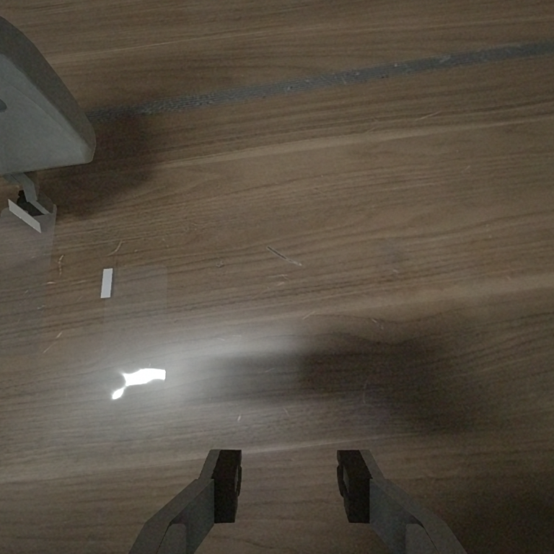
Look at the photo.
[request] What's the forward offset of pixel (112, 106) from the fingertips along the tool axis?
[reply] 149mm
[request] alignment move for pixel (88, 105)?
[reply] left 228mm, then up 290mm
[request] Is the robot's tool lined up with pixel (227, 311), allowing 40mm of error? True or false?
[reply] false
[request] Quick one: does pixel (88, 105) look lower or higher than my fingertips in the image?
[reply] higher
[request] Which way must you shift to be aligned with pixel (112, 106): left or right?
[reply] left
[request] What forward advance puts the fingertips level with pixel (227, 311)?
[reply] 100mm
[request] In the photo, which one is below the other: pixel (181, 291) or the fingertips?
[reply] the fingertips
